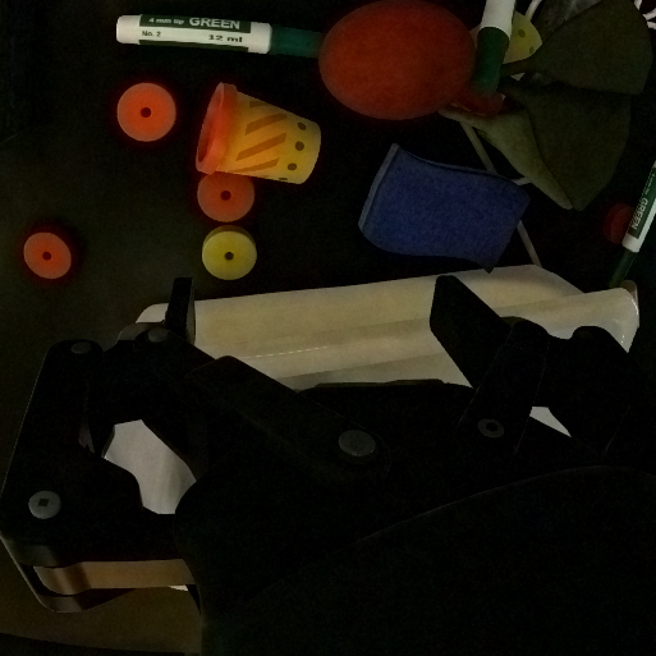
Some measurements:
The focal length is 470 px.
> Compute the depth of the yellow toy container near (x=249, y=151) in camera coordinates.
Its depth is about 223 millimetres.
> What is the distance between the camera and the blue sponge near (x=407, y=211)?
Maybe 287 millimetres.
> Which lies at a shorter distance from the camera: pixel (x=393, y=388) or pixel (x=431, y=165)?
Pixel (x=393, y=388) is closer.
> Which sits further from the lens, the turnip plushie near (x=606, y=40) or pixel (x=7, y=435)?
Pixel (x=7, y=435).
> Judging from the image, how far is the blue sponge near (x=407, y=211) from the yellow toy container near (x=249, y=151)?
111 millimetres or so.
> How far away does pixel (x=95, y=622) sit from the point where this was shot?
632 millimetres, roughly.
